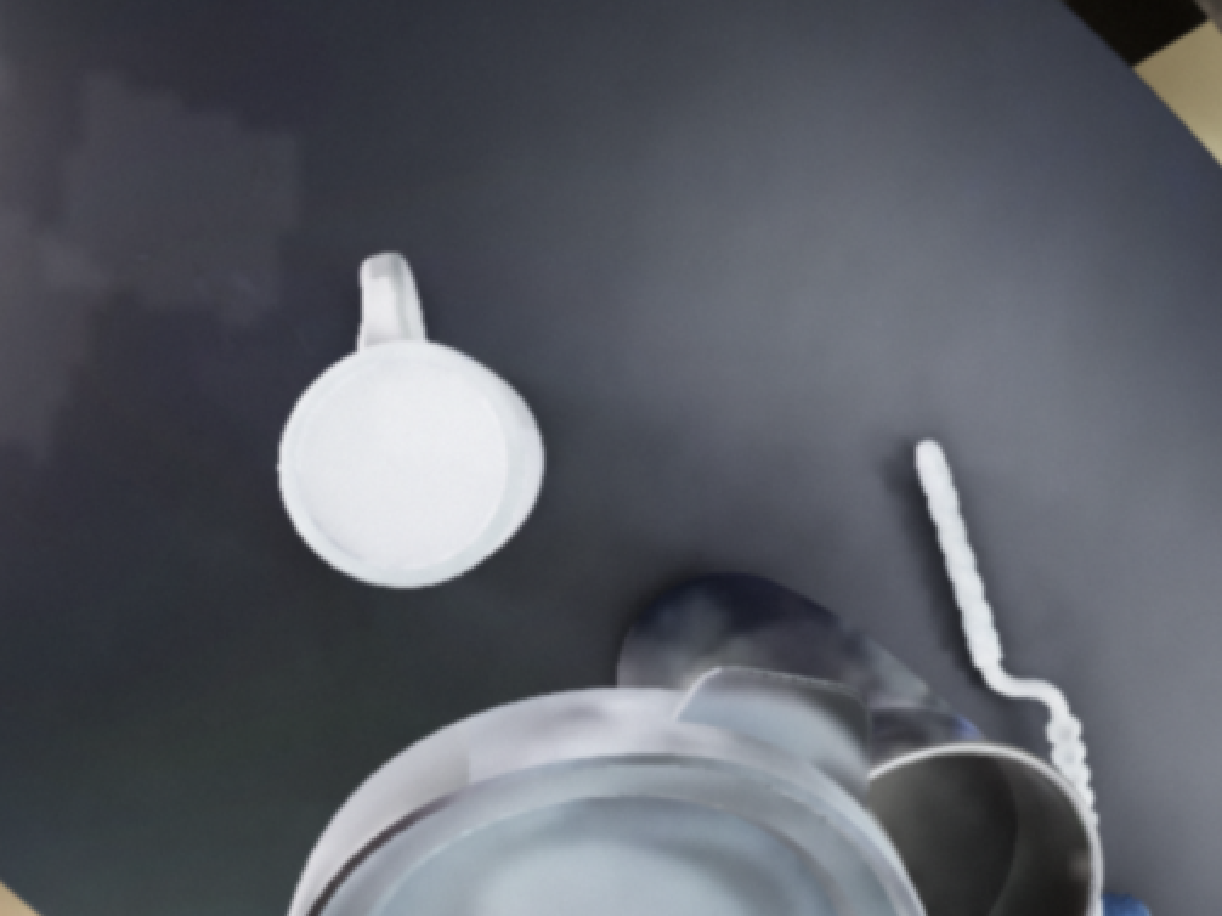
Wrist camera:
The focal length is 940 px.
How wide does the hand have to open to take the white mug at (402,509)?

Measured across, the white mug at (402,509) comes to 7.0 cm.

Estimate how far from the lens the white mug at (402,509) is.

In this image, the depth of the white mug at (402,509) is roughly 27.0 cm.

